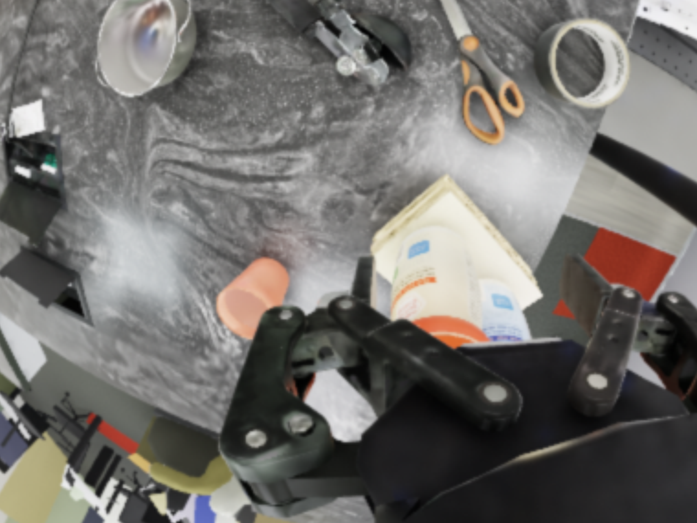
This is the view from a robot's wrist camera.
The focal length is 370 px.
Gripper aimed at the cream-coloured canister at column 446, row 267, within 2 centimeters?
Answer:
No
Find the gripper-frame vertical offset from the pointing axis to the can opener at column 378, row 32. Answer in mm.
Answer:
138 millimeters up
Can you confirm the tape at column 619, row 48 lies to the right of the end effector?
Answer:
Yes
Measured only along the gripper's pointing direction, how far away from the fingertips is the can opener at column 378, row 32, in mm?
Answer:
187 millimeters
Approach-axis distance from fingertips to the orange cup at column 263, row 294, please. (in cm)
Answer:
17.2 centimeters
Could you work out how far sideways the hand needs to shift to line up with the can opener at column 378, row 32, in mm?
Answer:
51 millimeters to the left
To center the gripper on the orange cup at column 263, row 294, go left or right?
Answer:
Left
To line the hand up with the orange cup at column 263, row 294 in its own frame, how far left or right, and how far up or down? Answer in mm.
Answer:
181 millimeters to the left / 120 millimeters down
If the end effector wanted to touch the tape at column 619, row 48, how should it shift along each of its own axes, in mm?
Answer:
175 millimeters to the right / 141 millimeters up / 164 millimeters forward
